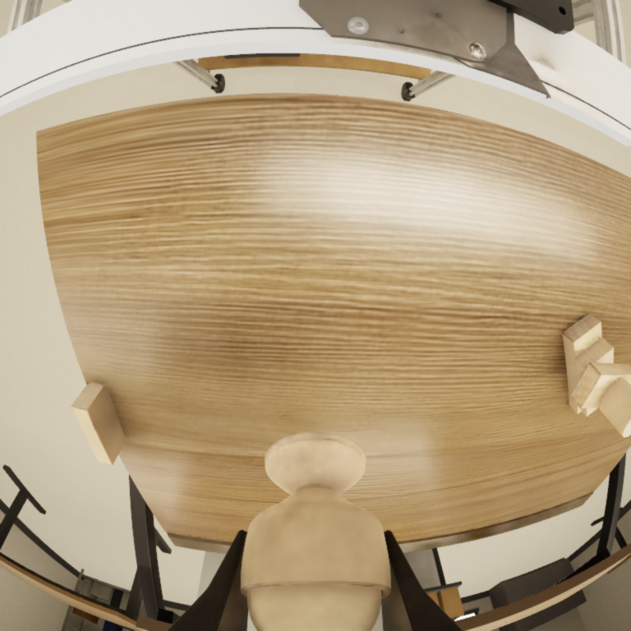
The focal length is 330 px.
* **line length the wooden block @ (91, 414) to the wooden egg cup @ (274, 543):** 174 millimeters
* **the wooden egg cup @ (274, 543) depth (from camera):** 75 millimeters
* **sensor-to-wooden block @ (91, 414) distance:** 178 millimeters
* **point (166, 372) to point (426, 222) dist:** 179 millimeters
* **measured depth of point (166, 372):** 194 millimeters
